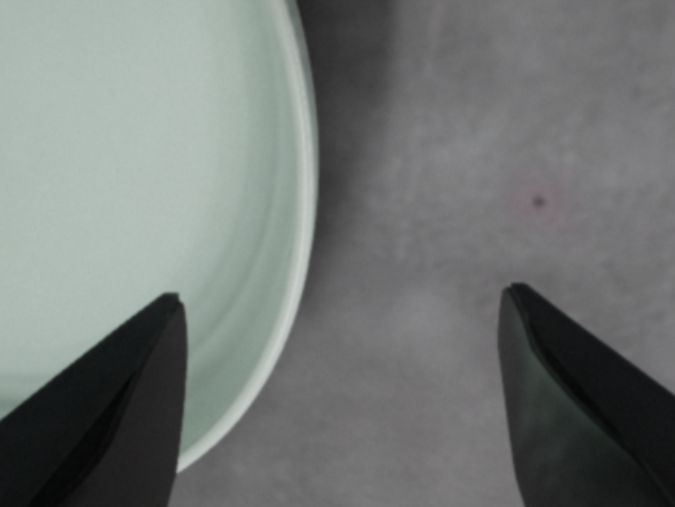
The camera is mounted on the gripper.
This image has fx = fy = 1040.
1. which of the surface at x=495, y=238 and the surface at x=669, y=11 does the camera see from farther away
[A] the surface at x=669, y=11
[B] the surface at x=495, y=238
[B] the surface at x=495, y=238
2. Find the distance between the surface at x=638, y=438 and the camera.
[A] 0.091 m
[B] 0.174 m
[A] 0.091 m
3. Depth order question: does the surface at x=111, y=439 come after the surface at x=104, y=116 going away from the camera?
[A] No
[B] Yes
[A] No
